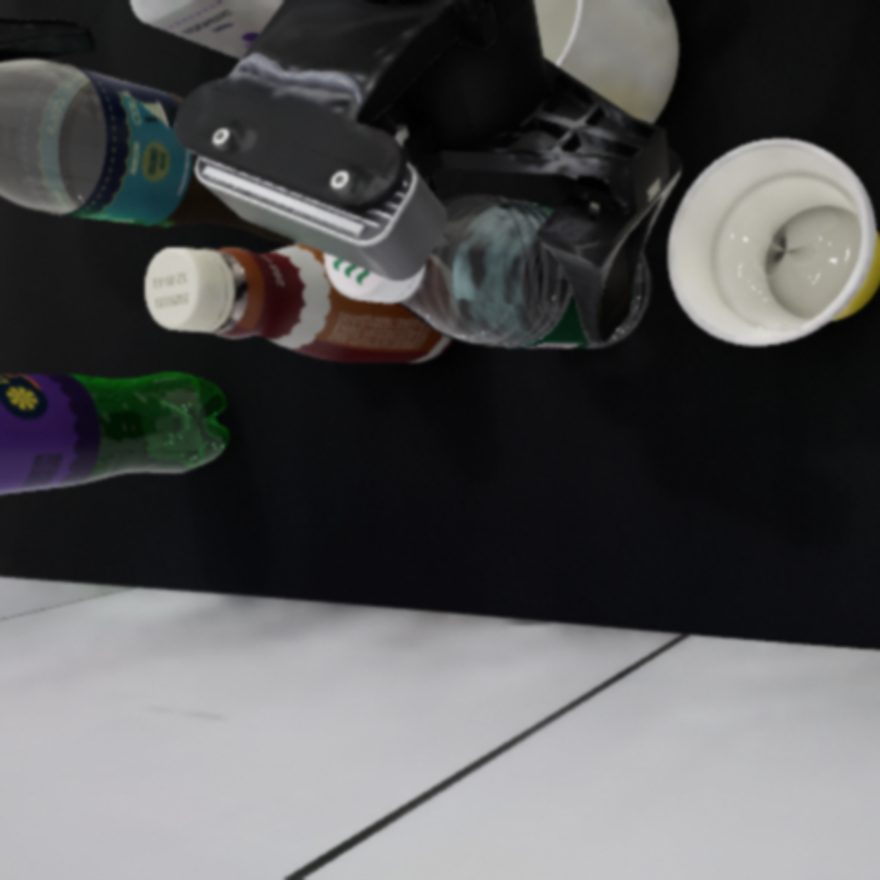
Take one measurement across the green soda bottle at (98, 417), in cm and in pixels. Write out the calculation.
Real size ~ 5.8 cm
Edge pixels: (98, 376), (100, 480)
Size in the image = sqrt((100 - 98)**2 + (480 - 376)**2) = 104 px
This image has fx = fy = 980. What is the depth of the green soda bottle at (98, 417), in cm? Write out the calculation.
Depth = focal length * real size / size in the image = 980 * 5.8 / 104 = 54.7 cm
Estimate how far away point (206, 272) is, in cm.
38.6
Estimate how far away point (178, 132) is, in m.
0.277
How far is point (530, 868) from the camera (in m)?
0.246
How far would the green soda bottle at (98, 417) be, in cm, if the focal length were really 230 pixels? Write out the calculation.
Depth = focal length * real size / size in the image = 230 * 5.8 / 104 = 12.8 cm
